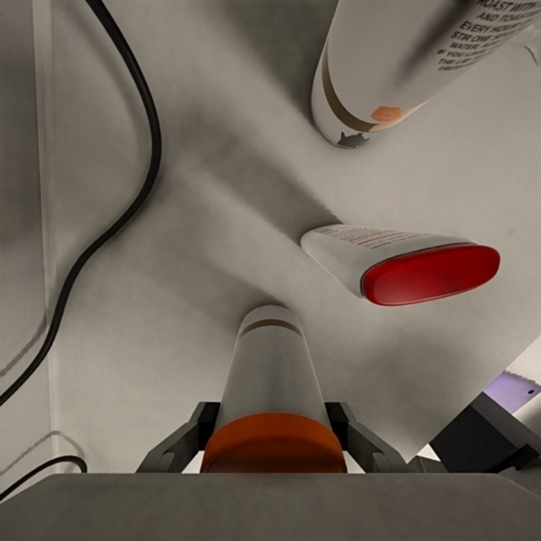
How far back from the lens is the white can located at x=280, y=359?
Options: 18.4 cm | 4.3 cm | 6.9 cm | 11.3 cm
Answer: 11.3 cm
How far back from the lens is point x=194, y=322?
Options: 92.6 cm | 19.8 cm | 42.9 cm
Answer: 19.8 cm
How far back from the lens is the white container located at x=415, y=258?
Options: 5.5 cm | 23.2 cm | 2.7 cm | 11.3 cm
Answer: 5.5 cm
How far back from the lens is point x=293, y=39?
Options: 4.0 cm | 21.8 cm | 12.4 cm | 7.0 cm
Answer: 12.4 cm
How far back from the lens is point x=527, y=166?
Options: 30.9 cm | 7.4 cm | 15.1 cm
Answer: 15.1 cm
How far back from the lens is point x=361, y=70?
Options: 3.6 cm | 7.9 cm
Answer: 7.9 cm
